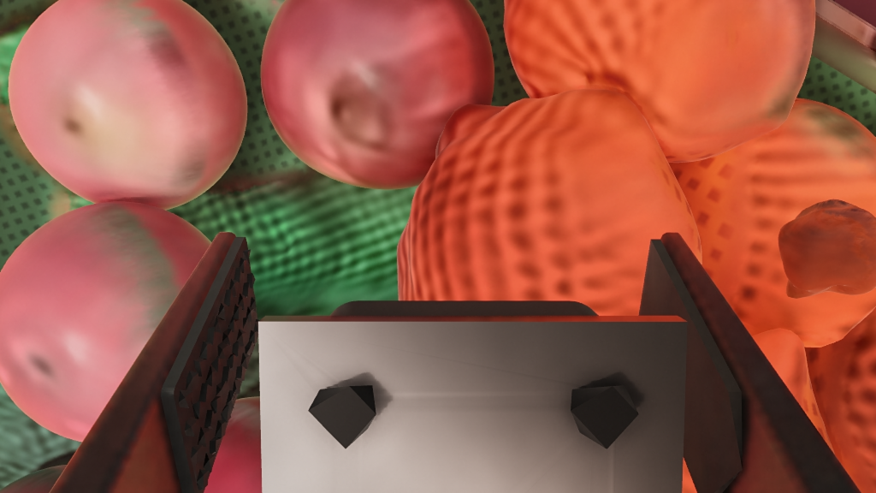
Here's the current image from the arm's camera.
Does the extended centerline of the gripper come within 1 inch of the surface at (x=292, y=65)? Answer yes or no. no
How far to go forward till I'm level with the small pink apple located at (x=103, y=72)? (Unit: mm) 95
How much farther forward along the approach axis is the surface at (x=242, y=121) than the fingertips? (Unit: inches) 4.9
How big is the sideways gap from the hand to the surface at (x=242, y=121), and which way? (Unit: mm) left by 74
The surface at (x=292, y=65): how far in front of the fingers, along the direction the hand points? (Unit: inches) 4.3
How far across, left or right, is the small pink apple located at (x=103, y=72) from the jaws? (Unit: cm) left by 10.7
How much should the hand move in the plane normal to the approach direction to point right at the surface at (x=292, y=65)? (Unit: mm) left by 50, up by 17
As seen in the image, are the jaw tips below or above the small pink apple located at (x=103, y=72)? below
